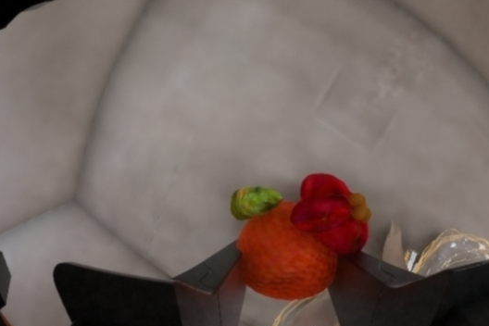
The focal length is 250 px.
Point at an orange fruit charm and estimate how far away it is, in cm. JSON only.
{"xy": [319, 222], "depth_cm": 7.3}
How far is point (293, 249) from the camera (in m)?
0.075
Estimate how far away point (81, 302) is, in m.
0.035
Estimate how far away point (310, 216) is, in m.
0.073
